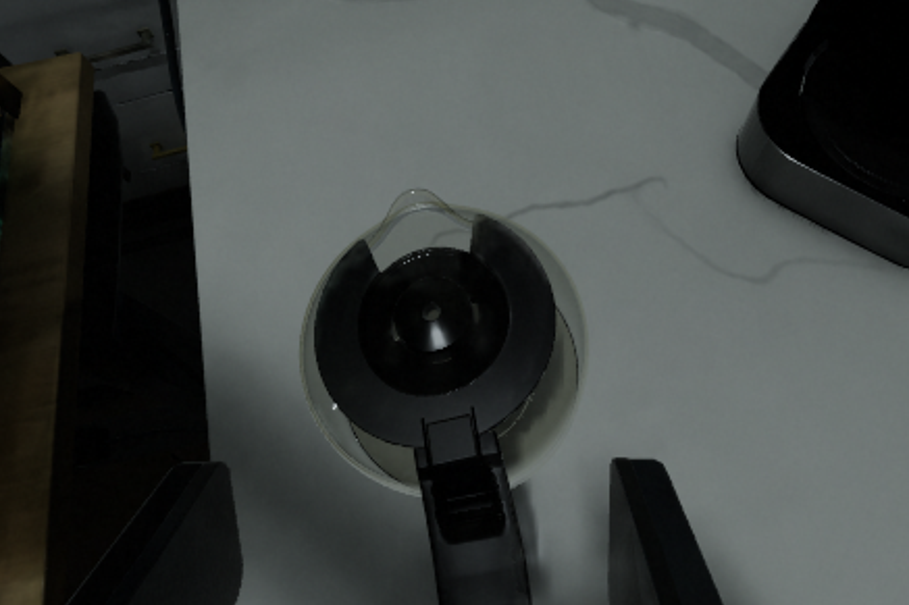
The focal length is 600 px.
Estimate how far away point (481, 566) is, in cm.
19.5
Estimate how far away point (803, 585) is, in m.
0.27
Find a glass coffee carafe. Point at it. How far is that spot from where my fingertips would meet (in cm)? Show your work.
Where the fingertips would meet: pixel (426, 504), depth: about 8.3 cm
Glass coffee carafe: pixel (429, 300), depth: about 22.6 cm
Ahead = object depth - fingertip depth = 22.6 - 8.3 = 14.3 cm
Right of the fingertips: about -1.3 cm
Down from the fingertips: about -1.5 cm
Total distance = sqrt(ahead^2 + right^2 + down^2) = sqrt(14.3^2 + (-1.3)^2 + (-1.5)^2) = 14.4 cm
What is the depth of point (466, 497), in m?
0.21
